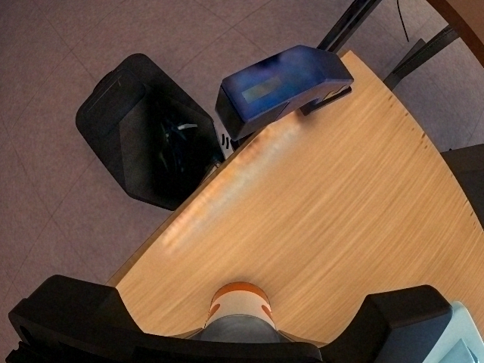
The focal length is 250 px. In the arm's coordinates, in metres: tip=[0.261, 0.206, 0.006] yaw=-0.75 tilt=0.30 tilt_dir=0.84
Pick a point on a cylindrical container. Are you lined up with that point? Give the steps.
Cylindrical container: at (223, 299)
Going straight down, the gripper lands at: (239, 308)
Error right in the picture ≈ -0.010 m
Error up in the picture ≈ 0.019 m
Picture right, in the arm's axes = (cos(yaw), sin(yaw)) = (cos(-0.75), sin(-0.75)) = (0.732, -0.682)
Picture up, in the arm's axes = (-sin(yaw), cos(yaw)) = (0.682, 0.732)
Move = error right × picture right + error up × picture up = -0.010 × (0.732, -0.682) + 0.019 × (0.682, 0.732) = (0.006, 0.021) m
Target = tip + move = (0.261, 0.206) + (0.006, 0.021) = (0.267, 0.227) m
Length of the move = √(0.006² + 0.021²) = 0.022 m
Lined up (within 0.02 m)? 0.022 ≥ 0.02, so no
